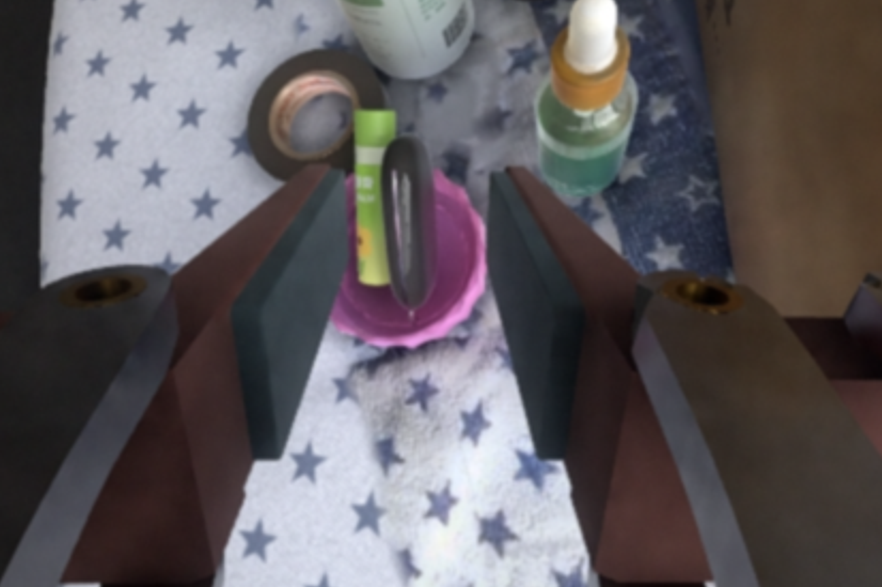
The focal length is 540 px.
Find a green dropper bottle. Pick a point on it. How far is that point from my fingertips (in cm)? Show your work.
Where the fingertips would meet: pixel (417, 217), depth ≈ 10.9 cm
Green dropper bottle: pixel (590, 161), depth ≈ 17.0 cm
Forward = object depth - fingertip depth = 17.0 - 10.9 = 6.1 cm
Right of the fingertips ≈ 5.3 cm
Down from the fingertips ≈ -2.4 cm
Straight-line distance = sqrt(forward^2 + right^2 + down^2) = sqrt(6.1^2 + 5.3^2 + (-2.4)^2) = 8.4 cm
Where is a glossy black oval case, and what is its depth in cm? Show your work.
Position in the image: (406, 197)
Edges: (403, 132), (416, 309)
Apparent size = sqrt((416 - 403)^2 + (309 - 132)^2) = 177 px
Real size ≈ 6.1 cm
Depth = focal length * real size / apparent size = 540 * 6.1 / 177 = 18.6 cm
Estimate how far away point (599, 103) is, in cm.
14.6
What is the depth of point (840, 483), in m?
0.025
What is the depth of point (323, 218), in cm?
8.4
